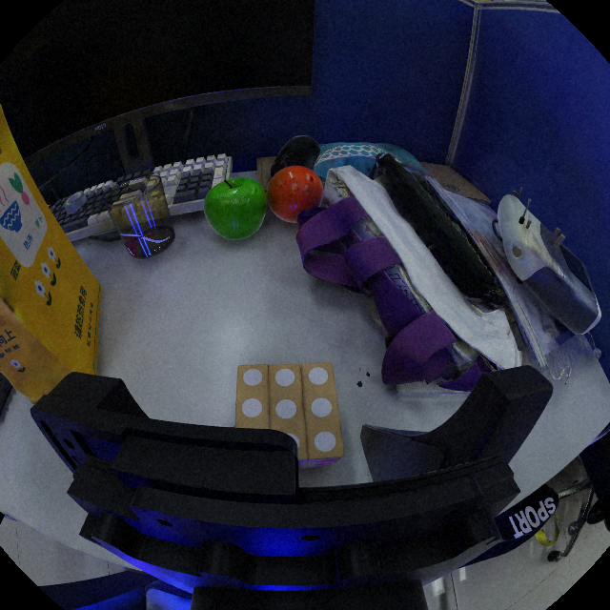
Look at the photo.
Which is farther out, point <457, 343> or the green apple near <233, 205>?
green apple near <233, 205>
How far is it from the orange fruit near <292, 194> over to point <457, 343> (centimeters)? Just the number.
23.8
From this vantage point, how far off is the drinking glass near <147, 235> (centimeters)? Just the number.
28.0
